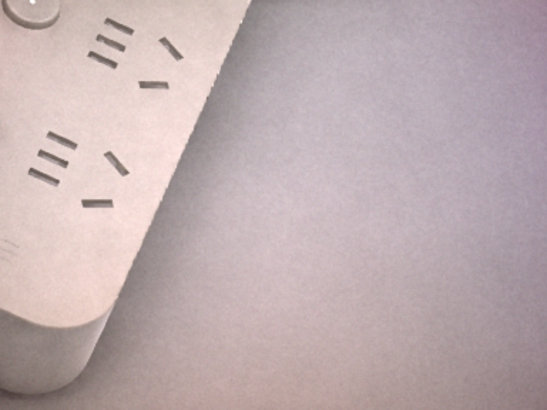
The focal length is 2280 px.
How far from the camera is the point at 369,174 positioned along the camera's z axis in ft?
2.040

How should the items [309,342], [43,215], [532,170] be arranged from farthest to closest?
[532,170], [309,342], [43,215]

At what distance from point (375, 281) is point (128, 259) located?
8.6cm

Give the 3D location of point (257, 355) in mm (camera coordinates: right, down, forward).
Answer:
(-4, 38, 575)

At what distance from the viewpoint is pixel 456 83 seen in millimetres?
651

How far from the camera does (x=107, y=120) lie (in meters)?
0.564

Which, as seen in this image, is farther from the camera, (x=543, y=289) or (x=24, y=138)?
(x=543, y=289)

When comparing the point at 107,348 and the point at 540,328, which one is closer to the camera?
the point at 107,348

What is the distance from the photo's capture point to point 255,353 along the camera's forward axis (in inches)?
22.66

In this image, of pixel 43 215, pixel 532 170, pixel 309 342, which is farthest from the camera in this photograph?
pixel 532 170

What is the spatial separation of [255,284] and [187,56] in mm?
61

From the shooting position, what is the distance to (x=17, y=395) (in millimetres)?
548

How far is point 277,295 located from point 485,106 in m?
0.099

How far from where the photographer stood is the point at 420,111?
0.641 meters

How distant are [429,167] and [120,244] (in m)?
0.119

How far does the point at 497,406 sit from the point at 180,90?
0.379 feet

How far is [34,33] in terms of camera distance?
22.54 inches

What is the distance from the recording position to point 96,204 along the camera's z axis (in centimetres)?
55.0

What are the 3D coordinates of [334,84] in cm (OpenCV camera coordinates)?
(1.7, -3.4, 63.7)

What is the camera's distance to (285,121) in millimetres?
624

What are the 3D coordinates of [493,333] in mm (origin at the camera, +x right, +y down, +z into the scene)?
(58, 34, 602)

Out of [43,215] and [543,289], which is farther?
[543,289]

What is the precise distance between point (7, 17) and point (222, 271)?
3.35 inches
